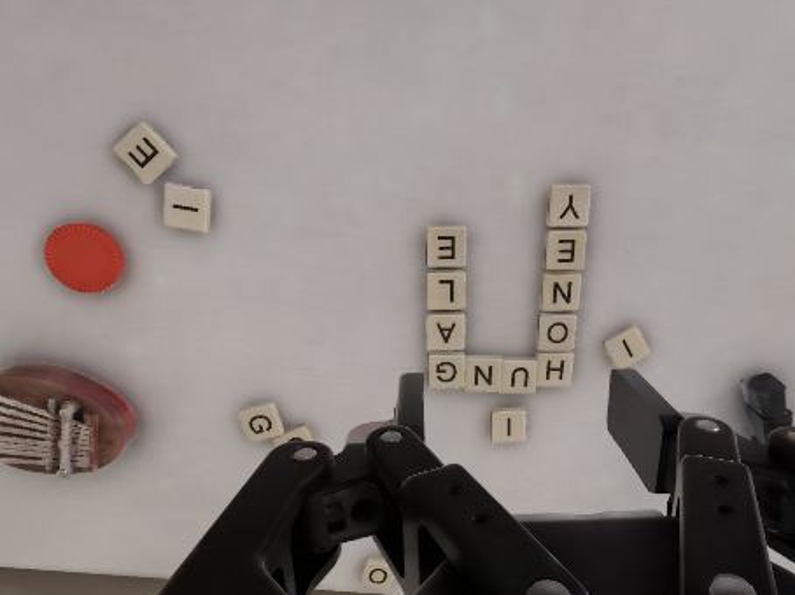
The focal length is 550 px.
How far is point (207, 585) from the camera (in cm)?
8.0
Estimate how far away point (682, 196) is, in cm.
26.3
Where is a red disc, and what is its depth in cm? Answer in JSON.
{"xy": [90, 249], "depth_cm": 24.8}
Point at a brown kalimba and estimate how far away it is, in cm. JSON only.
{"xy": [30, 415], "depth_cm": 25.4}
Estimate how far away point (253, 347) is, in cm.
27.6
